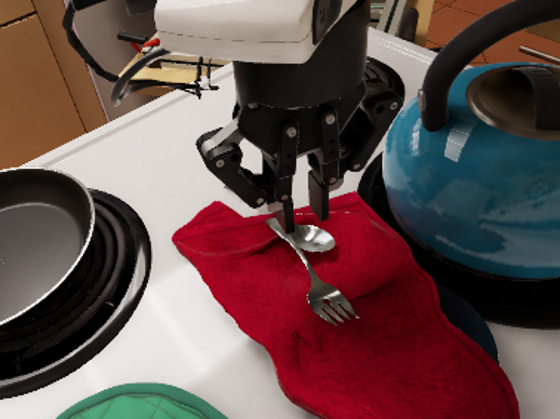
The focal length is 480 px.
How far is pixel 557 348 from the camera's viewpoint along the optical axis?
0.382 m

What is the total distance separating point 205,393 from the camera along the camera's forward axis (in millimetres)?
358

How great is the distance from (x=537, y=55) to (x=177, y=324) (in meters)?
0.689

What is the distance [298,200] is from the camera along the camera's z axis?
1.622 ft

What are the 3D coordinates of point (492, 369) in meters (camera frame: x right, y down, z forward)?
(0.134, 0.103, 0.331)

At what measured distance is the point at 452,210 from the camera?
1.225 feet

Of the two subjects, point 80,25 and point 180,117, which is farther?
point 80,25

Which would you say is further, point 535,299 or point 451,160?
point 535,299

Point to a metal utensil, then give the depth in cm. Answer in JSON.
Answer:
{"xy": [316, 290], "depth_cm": 38.4}

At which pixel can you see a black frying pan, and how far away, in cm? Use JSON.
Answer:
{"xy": [39, 233], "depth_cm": 45.6}

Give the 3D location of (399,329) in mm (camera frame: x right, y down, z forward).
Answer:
(84, 87, 363)

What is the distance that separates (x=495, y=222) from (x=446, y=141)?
0.069 meters

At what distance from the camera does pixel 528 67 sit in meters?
0.409

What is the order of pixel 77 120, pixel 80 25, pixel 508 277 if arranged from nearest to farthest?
1. pixel 508 277
2. pixel 80 25
3. pixel 77 120

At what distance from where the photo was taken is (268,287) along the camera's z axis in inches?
15.80

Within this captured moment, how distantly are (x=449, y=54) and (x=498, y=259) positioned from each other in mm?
153

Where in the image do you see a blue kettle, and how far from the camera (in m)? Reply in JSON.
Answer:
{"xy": [473, 218], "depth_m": 0.367}

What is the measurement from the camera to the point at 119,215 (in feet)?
1.608

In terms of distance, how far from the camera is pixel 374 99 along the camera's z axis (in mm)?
309

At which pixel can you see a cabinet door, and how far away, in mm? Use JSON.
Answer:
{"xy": [20, 83], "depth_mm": 1451}

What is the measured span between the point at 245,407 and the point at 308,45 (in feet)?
0.889
